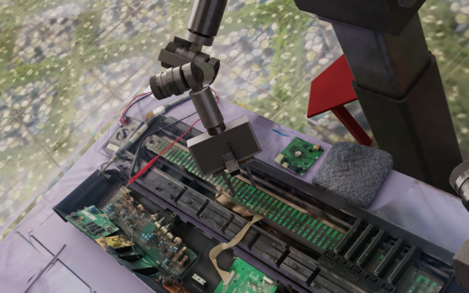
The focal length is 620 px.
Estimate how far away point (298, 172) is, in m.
1.57
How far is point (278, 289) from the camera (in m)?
1.35
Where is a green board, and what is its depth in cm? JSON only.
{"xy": [85, 219], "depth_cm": 168.8}
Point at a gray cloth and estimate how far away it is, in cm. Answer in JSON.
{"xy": [350, 181], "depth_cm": 144.6}
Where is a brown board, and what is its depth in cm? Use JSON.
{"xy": [169, 281], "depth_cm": 145.3}
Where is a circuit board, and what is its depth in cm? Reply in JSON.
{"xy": [150, 230], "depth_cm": 162.0}
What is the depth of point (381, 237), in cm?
129.0
